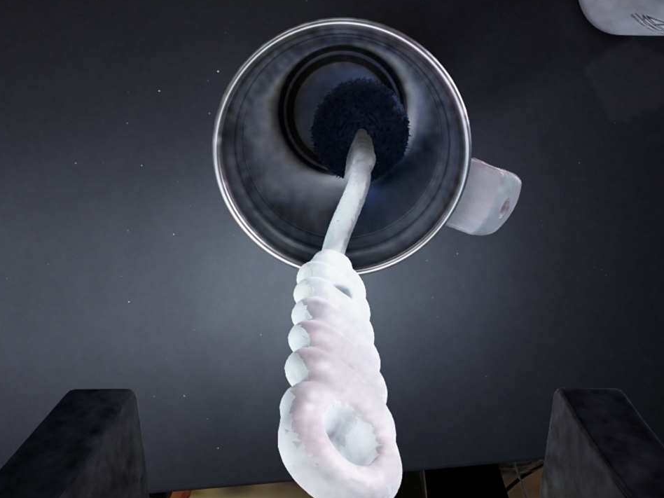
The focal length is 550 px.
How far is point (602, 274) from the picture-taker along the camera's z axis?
1.412ft

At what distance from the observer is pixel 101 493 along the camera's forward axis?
0.055m

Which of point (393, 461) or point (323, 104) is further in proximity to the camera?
point (323, 104)

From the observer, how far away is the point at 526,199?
0.414 m

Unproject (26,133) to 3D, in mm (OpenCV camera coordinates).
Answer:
(-223, -85, 406)

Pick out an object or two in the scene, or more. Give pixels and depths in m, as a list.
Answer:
- white brush (326, 382): 0.100 m

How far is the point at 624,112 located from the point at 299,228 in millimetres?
298

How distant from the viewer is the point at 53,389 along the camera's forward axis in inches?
18.48

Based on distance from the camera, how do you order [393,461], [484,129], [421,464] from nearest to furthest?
[393,461], [484,129], [421,464]

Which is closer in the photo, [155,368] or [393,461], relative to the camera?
[393,461]

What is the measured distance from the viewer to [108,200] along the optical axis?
420mm

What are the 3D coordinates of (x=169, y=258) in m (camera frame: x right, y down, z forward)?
(-0.127, 0.008, 0.433)

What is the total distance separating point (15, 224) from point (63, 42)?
14.3 centimetres

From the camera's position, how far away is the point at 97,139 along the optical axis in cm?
40.6

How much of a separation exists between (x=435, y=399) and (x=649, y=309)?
0.187 m

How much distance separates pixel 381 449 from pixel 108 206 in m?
0.382

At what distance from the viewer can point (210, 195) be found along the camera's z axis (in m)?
0.417

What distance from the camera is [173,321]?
0.449 m
